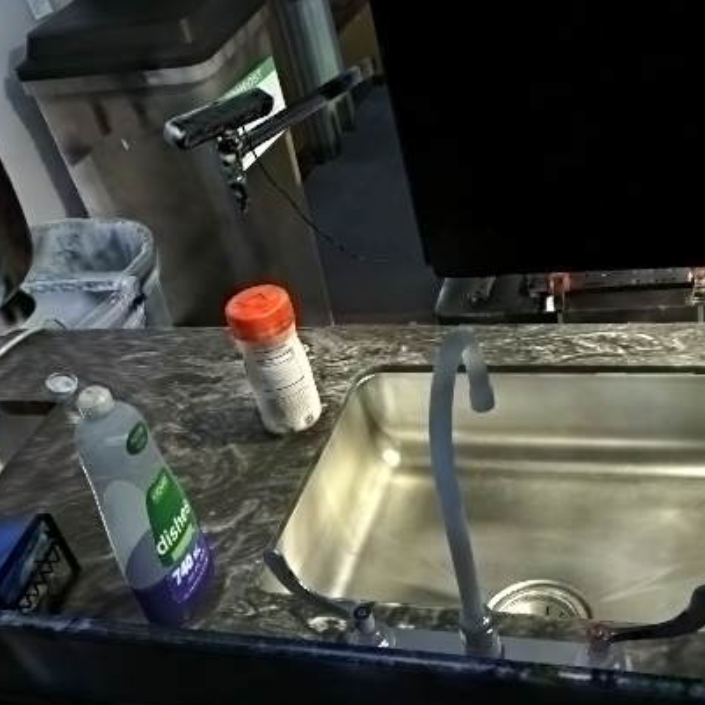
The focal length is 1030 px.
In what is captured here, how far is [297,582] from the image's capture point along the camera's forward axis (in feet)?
3.012

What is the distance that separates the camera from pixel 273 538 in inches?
43.00

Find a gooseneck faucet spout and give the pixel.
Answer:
(466, 575)

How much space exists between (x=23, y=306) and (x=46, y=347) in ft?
2.573

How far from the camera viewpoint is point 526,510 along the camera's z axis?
1.248 meters

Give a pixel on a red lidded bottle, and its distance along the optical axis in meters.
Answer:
(283, 375), 1.183 meters

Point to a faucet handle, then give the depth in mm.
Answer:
(598, 642), 806 mm

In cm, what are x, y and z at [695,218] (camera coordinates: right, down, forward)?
(18.5, -7.2, 54.9)

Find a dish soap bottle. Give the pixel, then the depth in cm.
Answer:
(167,588), 97.7 cm

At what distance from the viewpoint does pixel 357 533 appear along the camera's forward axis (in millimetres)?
1271

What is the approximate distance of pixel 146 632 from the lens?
88.0cm

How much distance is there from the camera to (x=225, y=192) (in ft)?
7.981

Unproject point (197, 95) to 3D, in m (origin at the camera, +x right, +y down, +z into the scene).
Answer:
(-0.336, -0.560, 2.296)

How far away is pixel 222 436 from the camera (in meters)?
1.264

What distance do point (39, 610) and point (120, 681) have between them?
0.606 ft

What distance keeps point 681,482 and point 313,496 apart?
17.51 inches

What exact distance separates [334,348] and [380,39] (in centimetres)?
84.0

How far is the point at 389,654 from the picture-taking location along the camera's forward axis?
799 mm
